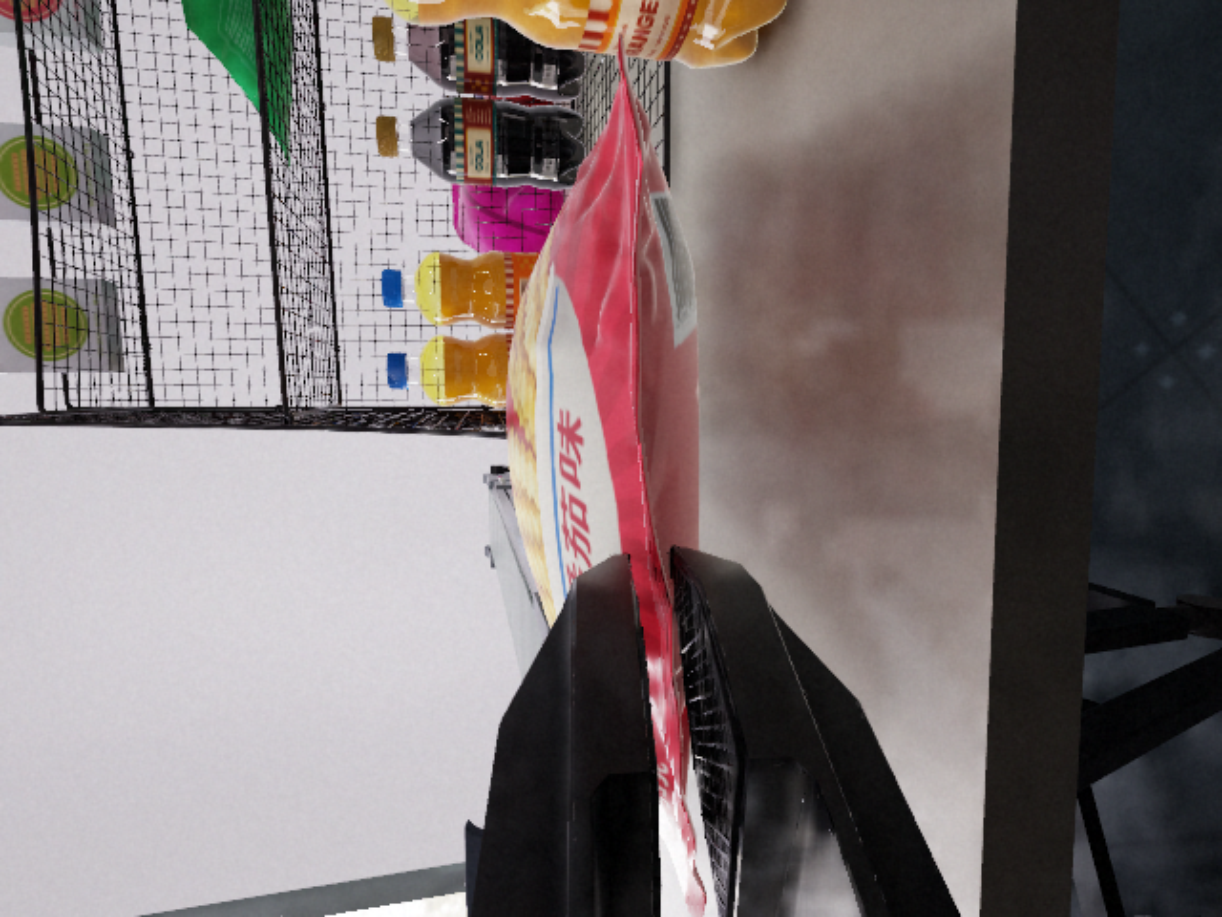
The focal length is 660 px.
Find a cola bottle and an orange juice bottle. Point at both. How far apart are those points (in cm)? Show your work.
Cola bottle: at (472, 127), depth ≈ 48.8 cm
Orange juice bottle: at (459, 362), depth ≈ 51.3 cm
Gap across the image ≈ 17.1 cm
Depth gap = 51.3 - 48.8 = 2.5 cm
Total distance = √(gap across the image² + depth gap²) = √(17.1² + 2.5²) = 17.3 cm
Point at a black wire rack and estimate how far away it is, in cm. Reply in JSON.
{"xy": [149, 411], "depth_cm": 52.9}
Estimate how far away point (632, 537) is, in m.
0.109
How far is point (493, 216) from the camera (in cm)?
67.5
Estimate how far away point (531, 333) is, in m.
0.137
